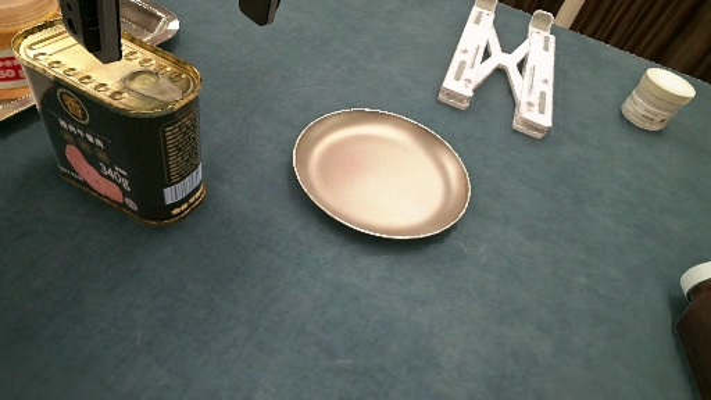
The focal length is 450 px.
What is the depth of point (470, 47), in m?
0.51
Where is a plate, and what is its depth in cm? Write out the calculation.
Position in the image: (377, 156)
Endpoints: (294, 145), (467, 202)
Size in pixels = √((467 - 294)² + (202 - 145)²) = 182 px
True size ≈ 13.9 cm
Distance from the camera = focal length × true size / size in pixels = 450 × 13.9 / 182 = 34.4 cm
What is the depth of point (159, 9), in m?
0.42
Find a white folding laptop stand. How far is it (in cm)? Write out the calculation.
Position in the image: (528, 89)
Endpoints: (458, 43), (553, 79)
Size in pixels = √((553 - 458)² + (79 - 43)²) = 102 px
True size ≈ 11.3 cm
Distance from the camera = focal length × true size / size in pixels = 450 × 11.3 / 102 = 49.9 cm
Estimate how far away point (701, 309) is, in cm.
29.4
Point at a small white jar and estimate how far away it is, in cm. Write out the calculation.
Position in the image: (658, 113)
Endpoints: (640, 127), (658, 96)
Size in pixels = √((658 - 640)² + (127 - 96)²) = 36 px
True size ≈ 3.7 cm
Distance from the camera = focal length × true size / size in pixels = 450 × 3.7 / 36 = 46.2 cm
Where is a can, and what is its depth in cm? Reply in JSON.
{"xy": [114, 139], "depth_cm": 23.5}
